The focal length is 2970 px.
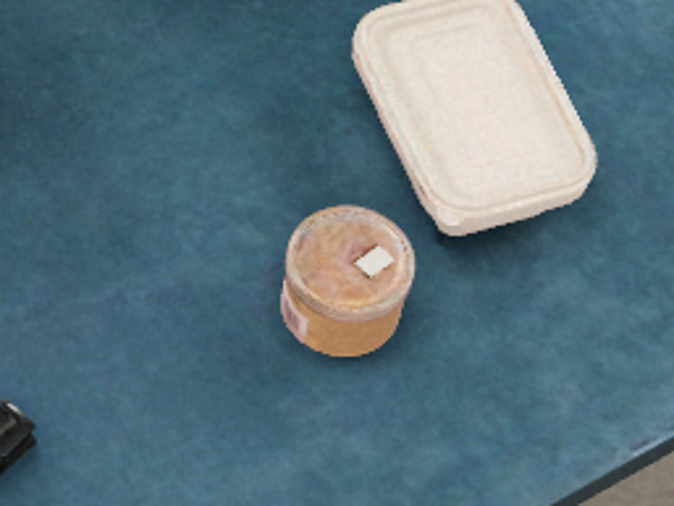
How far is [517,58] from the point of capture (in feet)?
6.843

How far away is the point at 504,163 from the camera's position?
203.1 centimetres

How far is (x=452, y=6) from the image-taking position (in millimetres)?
2106

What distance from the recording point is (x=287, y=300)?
1995mm

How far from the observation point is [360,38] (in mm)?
2074

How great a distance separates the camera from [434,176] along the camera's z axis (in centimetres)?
201.5

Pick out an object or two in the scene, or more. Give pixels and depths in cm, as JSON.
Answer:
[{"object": "jar", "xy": [310, 331], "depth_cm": 198.8}]

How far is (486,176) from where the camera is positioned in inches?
79.67
